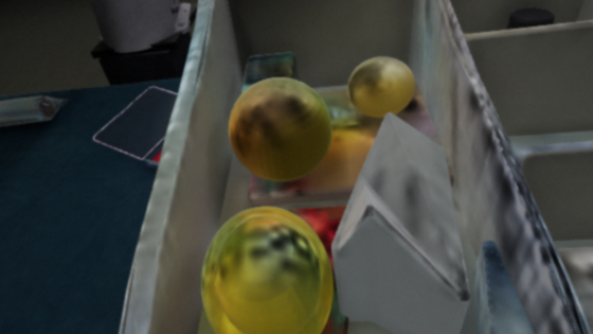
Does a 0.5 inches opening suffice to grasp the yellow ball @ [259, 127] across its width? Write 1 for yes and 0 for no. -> 0
